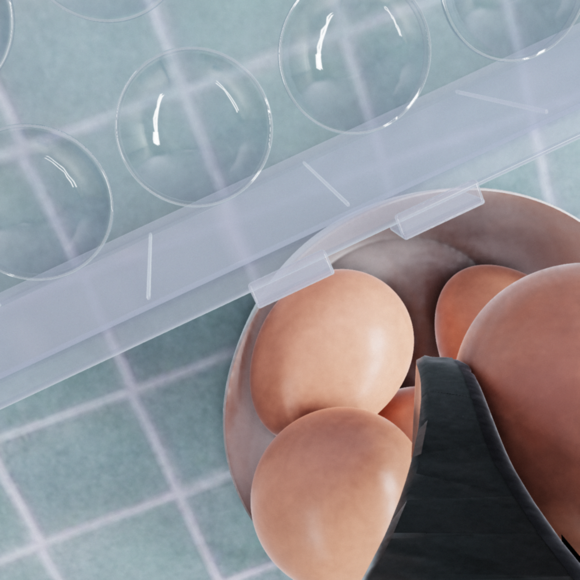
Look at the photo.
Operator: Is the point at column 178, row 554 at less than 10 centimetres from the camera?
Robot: Nope.
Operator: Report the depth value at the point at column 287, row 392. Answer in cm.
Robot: 18.4 centimetres.
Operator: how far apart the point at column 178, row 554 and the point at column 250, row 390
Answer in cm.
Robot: 7.1 centimetres.
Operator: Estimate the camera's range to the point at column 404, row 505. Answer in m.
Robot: 0.072 metres.
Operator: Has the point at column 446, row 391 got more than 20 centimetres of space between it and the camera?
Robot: Nope.
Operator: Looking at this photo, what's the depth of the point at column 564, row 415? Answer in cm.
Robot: 9.4 centimetres.
